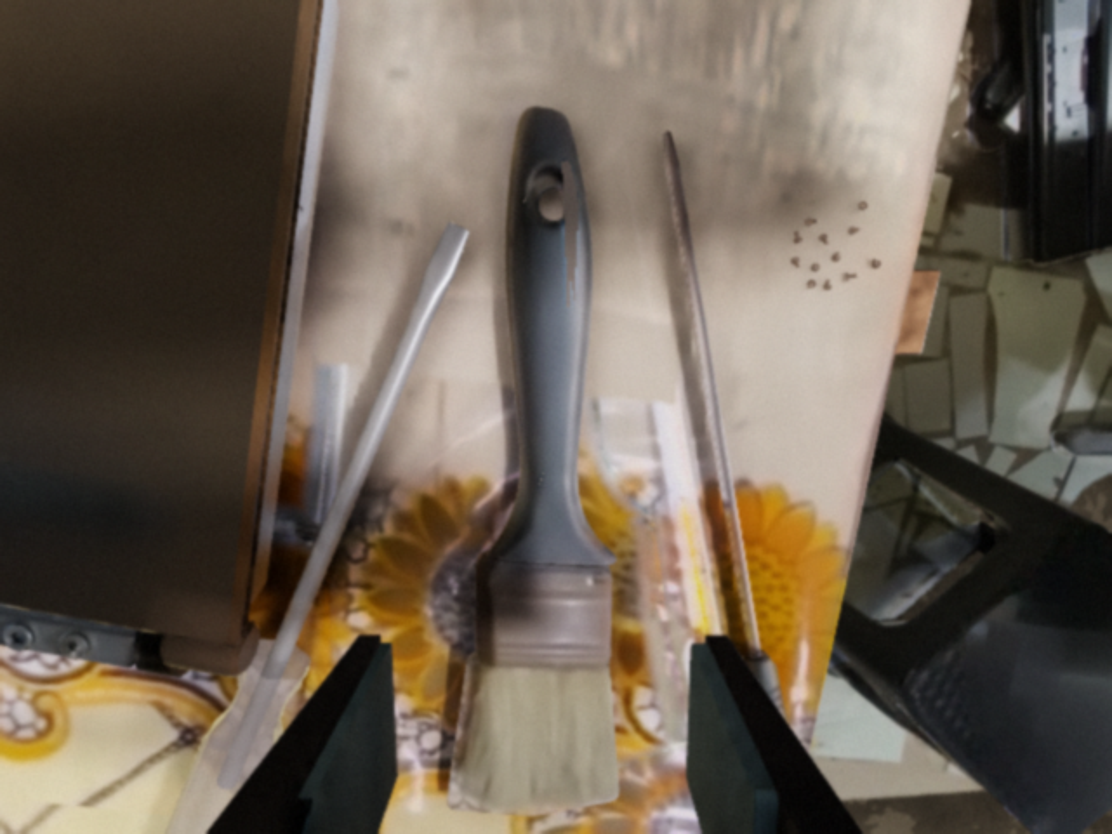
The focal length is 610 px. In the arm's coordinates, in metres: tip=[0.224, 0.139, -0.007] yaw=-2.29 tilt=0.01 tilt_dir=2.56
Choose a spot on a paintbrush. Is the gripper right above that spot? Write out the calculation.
Paintbrush: pixel (513, 751)
Where the gripper would land: (546, 584)
Offset right in the picture: about -0.010 m
Offset up in the picture: about -0.054 m
Picture right, in the arm's axes = (cos(yaw), sin(yaw)) = (cos(-2.29), sin(-2.29)) = (-0.659, -0.752)
Picture up, in the arm's axes = (-sin(yaw), cos(yaw)) = (0.752, -0.659)
Move = offset right * picture right + offset up * picture up = -0.010 * (-0.659, -0.752) + (-0.054) * (0.752, -0.659) = (-0.034, 0.043) m
New position = tip + move = (0.224, 0.139) + (-0.034, 0.043) = (0.190, 0.182) m
Distance to move = sqrt((-0.034)^2 + 0.043^2) = 0.055 m
Lined up (within 0.02 m)? 0.055 >= 0.02, so no
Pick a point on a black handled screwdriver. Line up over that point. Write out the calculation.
Black handled screwdriver: pixel (765, 676)
Where the gripper would land: (546, 584)
Offset right in the picture: about 0.064 m
Offset up in the picture: about -0.029 m
Picture right, in the arm's axes = (cos(yaw), sin(yaw)) = (cos(-2.29), sin(-2.29)) = (-0.659, -0.752)
Picture up, in the arm's axes = (-sin(yaw), cos(yaw)) = (0.752, -0.659)
Move = offset right * picture right + offset up * picture up = 0.064 * (-0.659, -0.752) + (-0.029) * (0.752, -0.659) = (-0.064, -0.029) m
New position = tip + move = (0.224, 0.139) + (-0.064, -0.029) = (0.160, 0.110) m
Distance to move = sqrt((-0.064)^2 + (-0.029)^2) = 0.070 m
Already lined up (within 0.02 m)? 0.070 >= 0.02, so no
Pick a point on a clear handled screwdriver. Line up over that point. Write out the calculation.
Clear handled screwdriver: pixel (254, 735)
Where the gripper would land: (546, 584)
Offset right in the picture: about -0.083 m
Offset up in the picture: about -0.043 m
Picture right, in the arm's axes = (cos(yaw), sin(yaw)) = (cos(-2.29), sin(-2.29)) = (-0.659, -0.752)
Picture up, in the arm's axes = (-sin(yaw), cos(yaw)) = (0.752, -0.659)
Move = offset right * picture right + offset up * picture up = -0.083 * (-0.659, -0.752) + (-0.043) * (0.752, -0.659) = (0.022, 0.091) m
New position = tip + move = (0.224, 0.139) + (0.022, 0.091) = (0.246, 0.230) m
Distance to move = sqrt(0.022^2 + 0.091^2) = 0.094 m
Already lined up (within 0.02 m)? 0.094 >= 0.02, so no
